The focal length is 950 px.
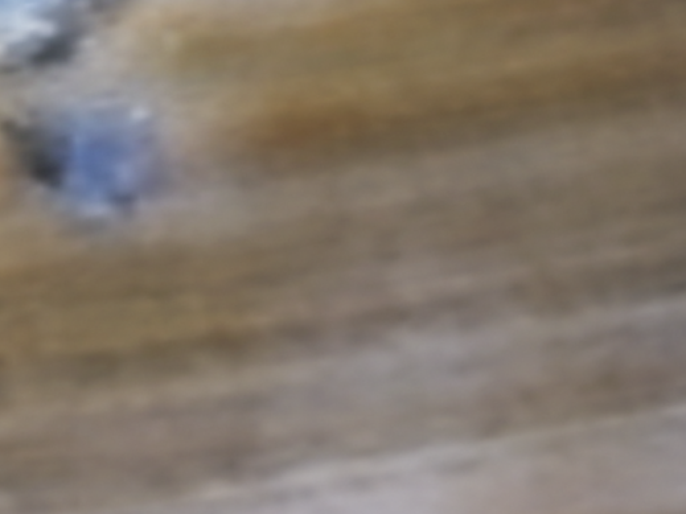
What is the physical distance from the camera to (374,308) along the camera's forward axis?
0.375 ft

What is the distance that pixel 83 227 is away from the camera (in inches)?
4.35

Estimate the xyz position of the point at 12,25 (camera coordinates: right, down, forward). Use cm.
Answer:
(-4.0, -2.8, 11.2)

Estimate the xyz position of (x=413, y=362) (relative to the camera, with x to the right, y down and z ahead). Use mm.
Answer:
(8, 12, 114)

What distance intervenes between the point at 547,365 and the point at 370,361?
2.1 centimetres

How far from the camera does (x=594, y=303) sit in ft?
0.39

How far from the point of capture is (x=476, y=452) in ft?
0.38

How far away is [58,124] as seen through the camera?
11.1 cm

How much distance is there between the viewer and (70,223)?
11.0 cm

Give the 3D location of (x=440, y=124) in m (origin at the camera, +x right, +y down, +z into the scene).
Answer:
(0.012, -0.016, 0.118)

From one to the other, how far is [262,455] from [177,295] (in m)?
0.02

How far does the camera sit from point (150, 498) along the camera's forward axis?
0.356ft

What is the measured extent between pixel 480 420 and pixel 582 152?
35 millimetres

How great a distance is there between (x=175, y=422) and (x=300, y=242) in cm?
2.6

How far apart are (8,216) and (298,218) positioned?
0.04 metres

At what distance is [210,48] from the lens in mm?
115

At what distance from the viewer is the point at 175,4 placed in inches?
4.52

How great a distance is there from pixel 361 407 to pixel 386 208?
24 mm
